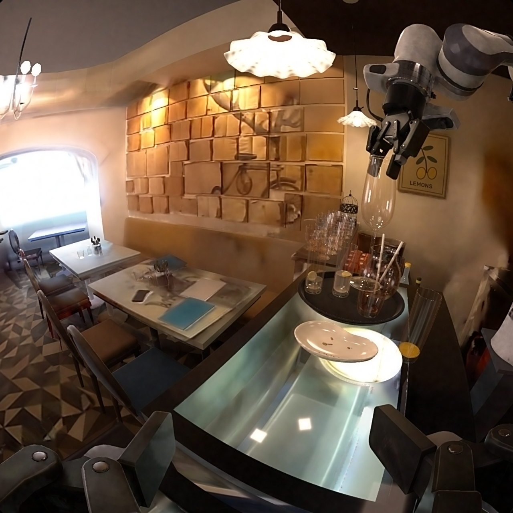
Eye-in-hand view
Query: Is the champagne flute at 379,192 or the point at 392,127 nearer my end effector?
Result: The champagne flute
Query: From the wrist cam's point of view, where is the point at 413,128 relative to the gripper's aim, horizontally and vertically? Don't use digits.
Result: Right by two hundred twenty-nine millimetres, then up by two hundred eighty-seven millimetres
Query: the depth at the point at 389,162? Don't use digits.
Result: Three hundred thirty-seven millimetres
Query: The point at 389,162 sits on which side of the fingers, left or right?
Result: Right
